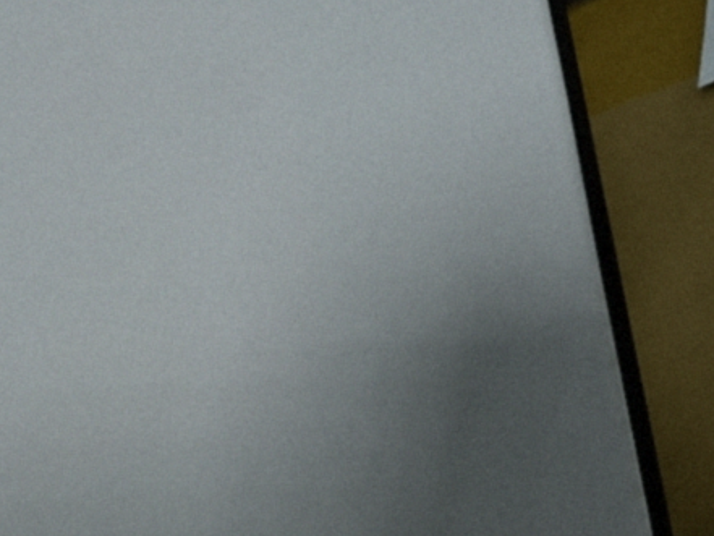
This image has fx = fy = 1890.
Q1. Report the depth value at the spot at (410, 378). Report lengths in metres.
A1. 0.084

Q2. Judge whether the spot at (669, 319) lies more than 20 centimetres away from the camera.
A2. yes

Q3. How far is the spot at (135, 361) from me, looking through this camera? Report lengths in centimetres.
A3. 8.5

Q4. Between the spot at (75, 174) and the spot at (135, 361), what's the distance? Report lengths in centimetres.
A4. 1.3

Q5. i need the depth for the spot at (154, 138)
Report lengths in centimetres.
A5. 9.5

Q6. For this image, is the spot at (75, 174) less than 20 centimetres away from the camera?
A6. yes

